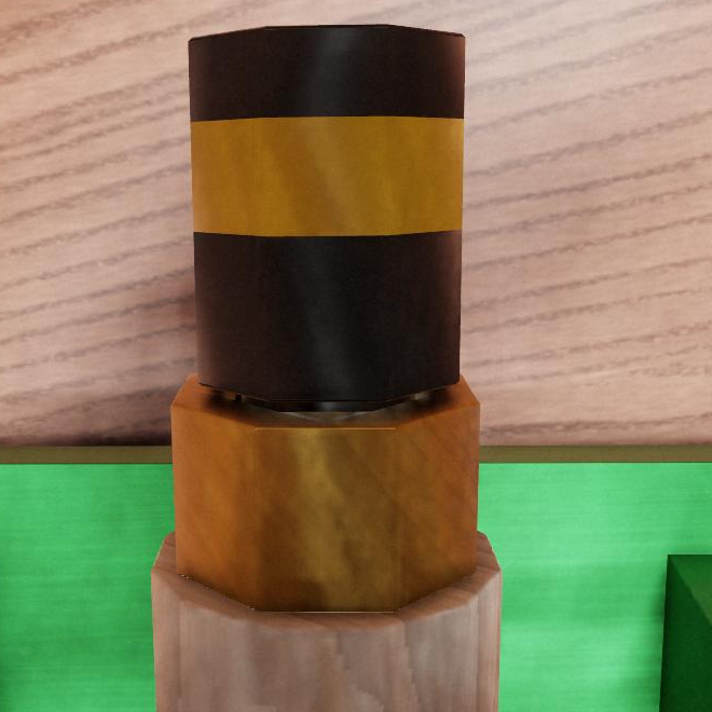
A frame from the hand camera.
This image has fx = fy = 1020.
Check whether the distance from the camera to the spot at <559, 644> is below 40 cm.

Yep

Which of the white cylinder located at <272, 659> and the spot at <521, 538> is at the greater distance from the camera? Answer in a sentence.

When the white cylinder located at <272, 659> and the spot at <521, 538> are compared by camera distance, the farther is the spot at <521, 538>.

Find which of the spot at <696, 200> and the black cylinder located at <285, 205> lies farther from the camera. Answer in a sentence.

Of the spot at <696, 200> and the black cylinder located at <285, 205>, the one with the larger depth is the spot at <696, 200>.

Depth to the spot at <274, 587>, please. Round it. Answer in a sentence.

From the lens, the spot at <274, 587> is about 7 cm away.

